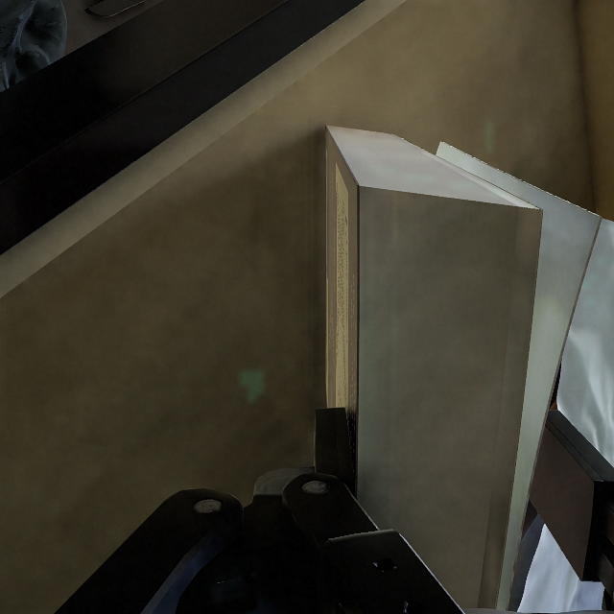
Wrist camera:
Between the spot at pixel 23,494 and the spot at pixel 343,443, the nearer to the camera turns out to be the spot at pixel 343,443.
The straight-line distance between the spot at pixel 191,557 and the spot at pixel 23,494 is 160 mm.
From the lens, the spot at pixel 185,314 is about 270 mm away.
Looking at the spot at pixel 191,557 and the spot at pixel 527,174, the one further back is the spot at pixel 527,174.
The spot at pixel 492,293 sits 118 mm from the camera.
